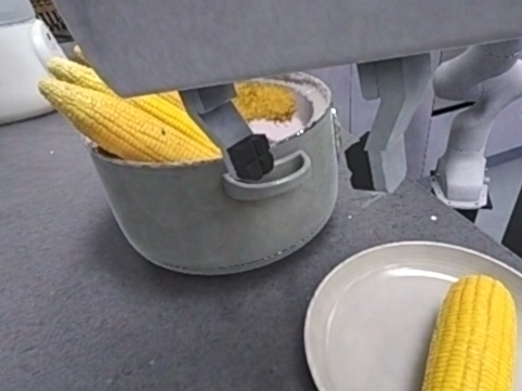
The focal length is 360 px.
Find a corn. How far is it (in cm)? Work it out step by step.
Pixel: (91, 120)
Opposite edges: (112, 152), (134, 108)
Size in pixels = √((134 - 112)² + (152 - 108)²) = 49 px
Physical size ≈ 4.3 cm
Distance = focal length × physical size / size in pixels = 360 × 4.3 / 49 = 31.6 cm
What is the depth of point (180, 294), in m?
0.354
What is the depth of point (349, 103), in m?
1.373
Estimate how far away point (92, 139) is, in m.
0.305
